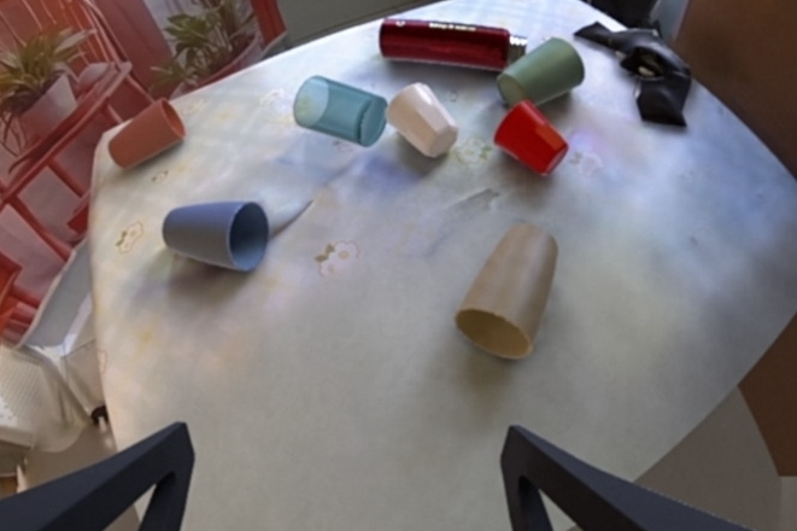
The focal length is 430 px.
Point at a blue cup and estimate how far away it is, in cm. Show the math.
Position in the image: (244, 225)
Opposite edges: (215, 201), (215, 264)
Size in the image = 264 - 201 = 63 px
Physical size: about 6.4 cm
Depth = focal length * physical size / size in the image = 430 * 6.4 / 63 = 43.7 cm
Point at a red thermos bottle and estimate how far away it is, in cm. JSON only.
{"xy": [443, 38], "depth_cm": 46.9}
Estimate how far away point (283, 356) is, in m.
0.396
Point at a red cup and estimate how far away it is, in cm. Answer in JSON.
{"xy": [535, 152], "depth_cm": 38.6}
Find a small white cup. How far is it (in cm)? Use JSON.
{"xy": [410, 109], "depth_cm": 42.1}
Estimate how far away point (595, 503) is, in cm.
6.4
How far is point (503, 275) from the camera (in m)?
0.316
